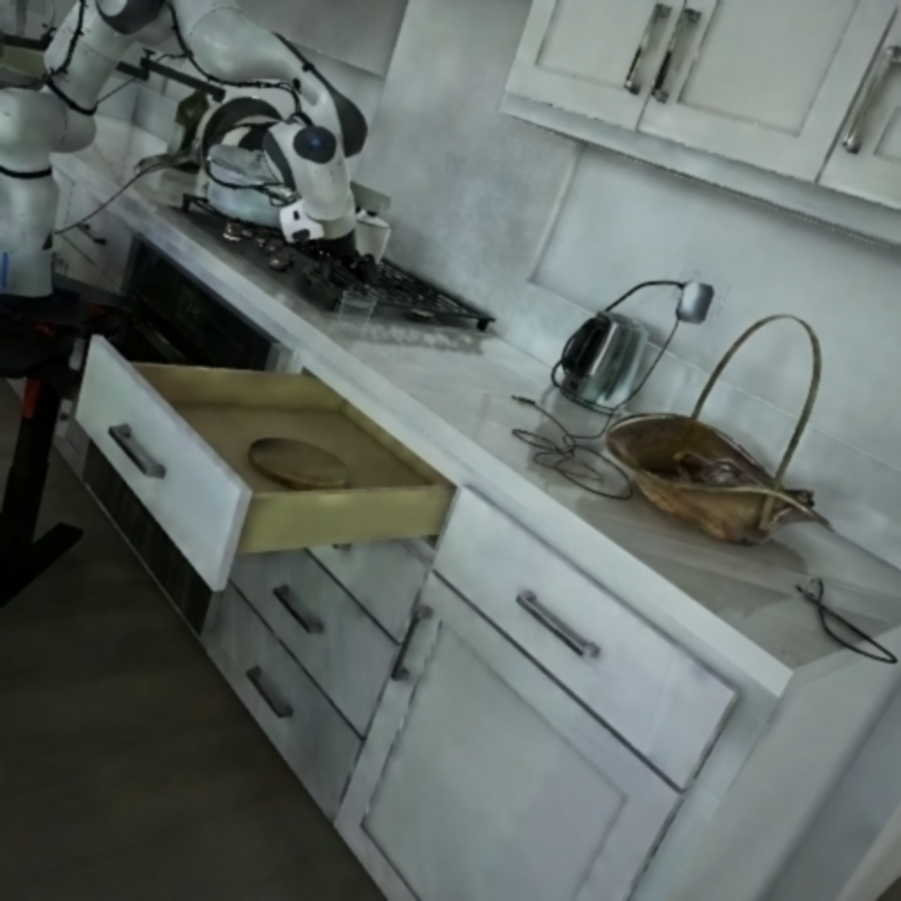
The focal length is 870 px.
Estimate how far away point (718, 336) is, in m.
1.779
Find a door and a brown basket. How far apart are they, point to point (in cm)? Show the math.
Door: at (518, 801), depth ~ 133.6 cm
Brown basket: at (757, 514), depth ~ 131.6 cm
Offset in the image plane ~ 57.0 cm
Depth offset = 133.6 - 131.6 = 2.0 cm
Distance = sqrt(offset in the image plane**2 + depth offset**2) = sqrt(57.0**2 + 2.0**2) = 57.0 cm
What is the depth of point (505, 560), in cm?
134.2
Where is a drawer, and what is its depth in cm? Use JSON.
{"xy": [511, 572], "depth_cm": 133.4}
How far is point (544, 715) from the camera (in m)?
1.288
